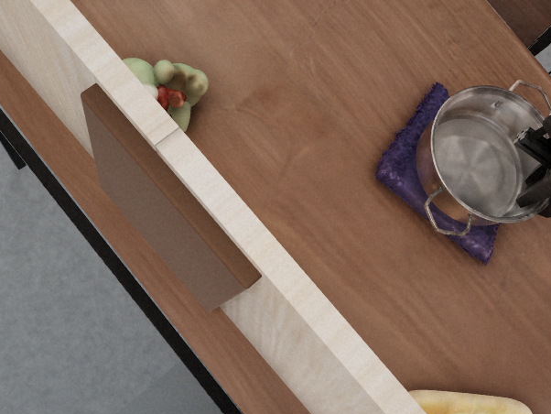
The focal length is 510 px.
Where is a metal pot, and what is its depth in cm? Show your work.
Position in the image: (483, 121)
Edges: (477, 85), (496, 223)
Size in the image = √((496 - 477)² + (223 - 85)²) = 139 px
Real size ≈ 10.3 cm
Distance = focal length × real size / size in the image = 510 × 10.3 / 139 = 37.8 cm
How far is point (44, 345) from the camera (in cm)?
103.0
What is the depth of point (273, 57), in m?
0.40
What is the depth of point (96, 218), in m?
0.36
